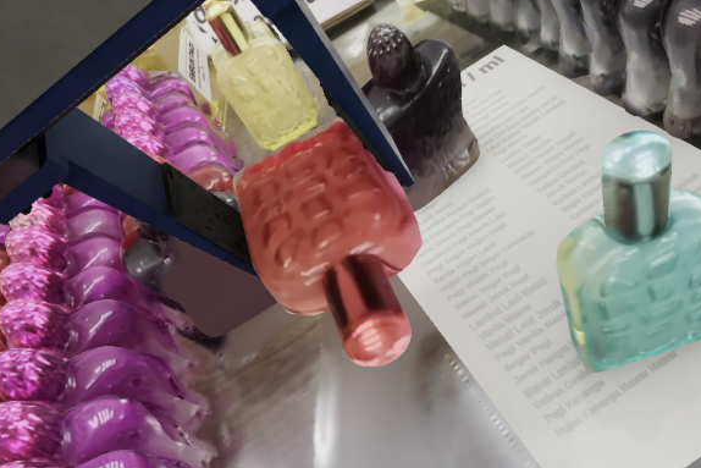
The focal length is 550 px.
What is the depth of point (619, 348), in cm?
23.7
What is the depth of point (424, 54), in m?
0.305
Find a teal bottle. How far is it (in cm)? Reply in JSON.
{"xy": [673, 287], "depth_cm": 21.0}
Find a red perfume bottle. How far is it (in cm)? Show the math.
Location: (348, 218)
Edges: (268, 290), (413, 212)
Span in the image = sqrt((413 - 268)^2 + (290 - 212)^2) = 165 px
True span: about 5.6 cm
Distance from the camera = focal length * true span / span in the image = 550 * 5.6 / 165 = 18.7 cm
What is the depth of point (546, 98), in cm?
38.0
